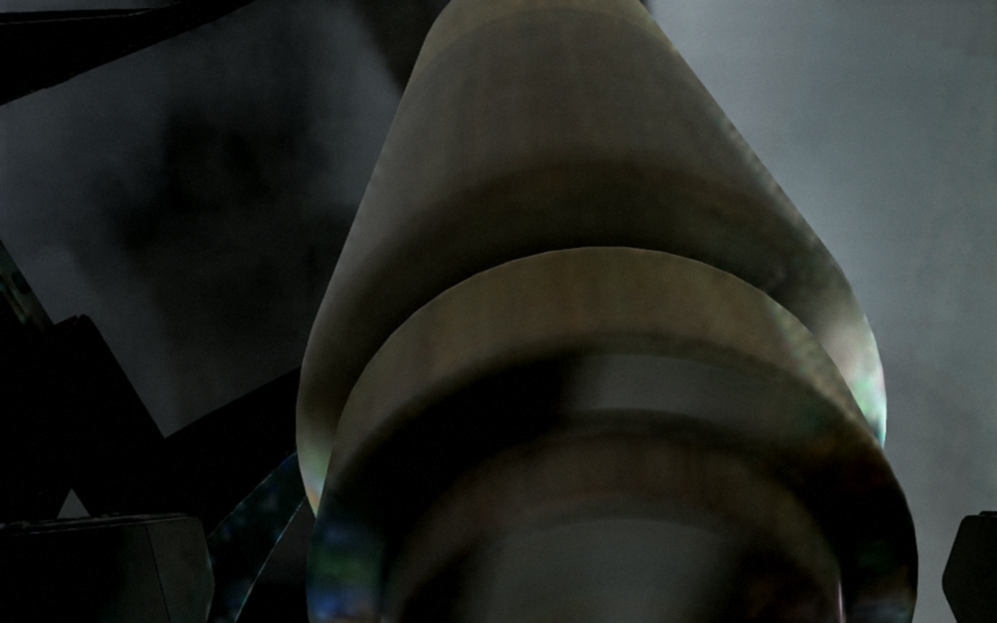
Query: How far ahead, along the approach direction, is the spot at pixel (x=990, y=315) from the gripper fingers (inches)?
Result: Roughly 7.5 in.
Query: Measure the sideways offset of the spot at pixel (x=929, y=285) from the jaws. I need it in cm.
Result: 12.4 cm right.
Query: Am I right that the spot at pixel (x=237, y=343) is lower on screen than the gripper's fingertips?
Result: No.
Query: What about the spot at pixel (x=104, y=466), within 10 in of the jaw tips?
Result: yes
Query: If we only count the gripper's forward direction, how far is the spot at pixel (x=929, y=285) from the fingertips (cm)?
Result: About 19.1 cm, forward only.
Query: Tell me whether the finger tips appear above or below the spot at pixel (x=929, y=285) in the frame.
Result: In the frame, the finger tips are below the spot at pixel (x=929, y=285).
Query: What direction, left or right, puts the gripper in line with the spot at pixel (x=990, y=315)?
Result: Should be right.
